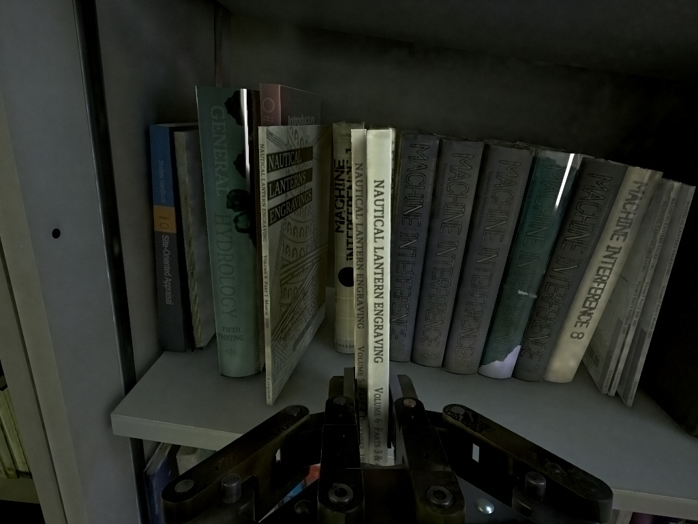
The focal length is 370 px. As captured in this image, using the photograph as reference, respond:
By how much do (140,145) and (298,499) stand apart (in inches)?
12.47

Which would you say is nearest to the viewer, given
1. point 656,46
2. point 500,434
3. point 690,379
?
point 500,434

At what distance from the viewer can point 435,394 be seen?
39.9 cm

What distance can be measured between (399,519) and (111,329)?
0.997 ft

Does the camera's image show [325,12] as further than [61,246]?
Yes

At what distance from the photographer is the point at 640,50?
356 mm

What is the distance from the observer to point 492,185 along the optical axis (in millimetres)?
359

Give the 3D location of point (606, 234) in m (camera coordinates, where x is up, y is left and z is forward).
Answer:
(0.028, -0.261, 0.378)

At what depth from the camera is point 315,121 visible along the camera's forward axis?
1.442 feet

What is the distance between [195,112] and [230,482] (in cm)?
40.1

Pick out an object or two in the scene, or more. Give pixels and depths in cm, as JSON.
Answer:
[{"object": "thin journal", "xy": [283, 250], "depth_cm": 32.6}, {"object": "pale book", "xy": [634, 187], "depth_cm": 36.0}, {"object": "grey volume", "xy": [582, 213], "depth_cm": 36.4}]

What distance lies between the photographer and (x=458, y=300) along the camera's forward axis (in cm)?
40.5

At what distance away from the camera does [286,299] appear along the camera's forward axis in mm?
350

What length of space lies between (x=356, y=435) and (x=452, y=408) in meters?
0.046

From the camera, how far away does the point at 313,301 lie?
0.440m

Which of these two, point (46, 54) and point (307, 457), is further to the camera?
point (46, 54)

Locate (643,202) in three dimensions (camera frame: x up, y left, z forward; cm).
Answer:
(5.8, -28.9, 36.6)

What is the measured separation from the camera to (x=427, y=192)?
1.209ft
